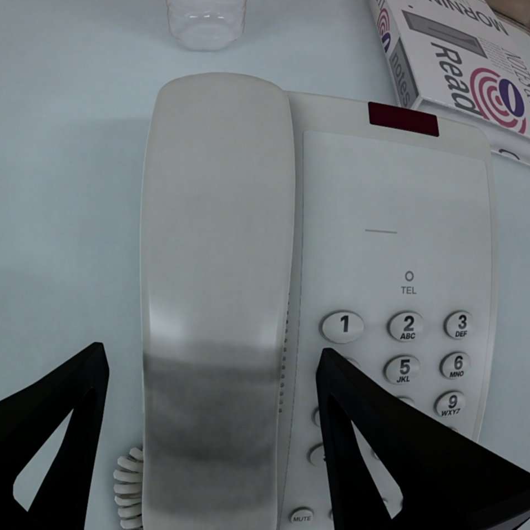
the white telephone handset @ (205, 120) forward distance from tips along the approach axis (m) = 0.039
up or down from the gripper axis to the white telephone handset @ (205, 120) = up
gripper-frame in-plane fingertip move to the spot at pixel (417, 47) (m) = right 0.156 and up 0.124
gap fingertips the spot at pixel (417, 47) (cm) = 27.7
